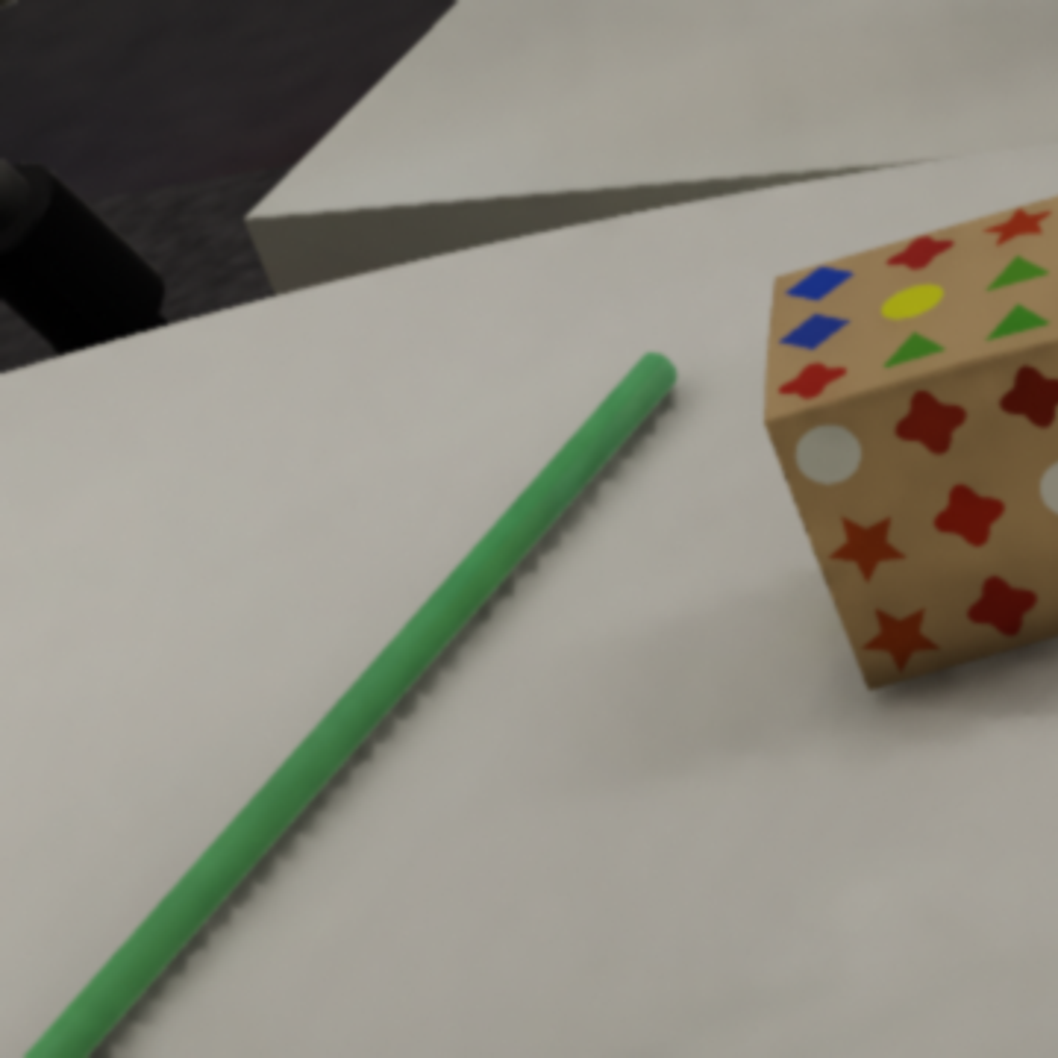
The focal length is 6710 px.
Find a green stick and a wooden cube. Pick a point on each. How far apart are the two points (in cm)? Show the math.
Green stick: at (462, 601), depth ≈ 119.1 cm
Wooden cube: at (912, 492), depth ≈ 110.7 cm
Gap in the image plane ≈ 8.2 cm
Depth gap = 119.1 - 110.7 = 8.4 cm
Distance = √(gap in the image plane² + depth gap²) = √(8.2² + 8.4²) = 11.7 cm
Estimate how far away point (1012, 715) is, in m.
1.102
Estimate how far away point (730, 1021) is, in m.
1.047
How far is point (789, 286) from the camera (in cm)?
114.2
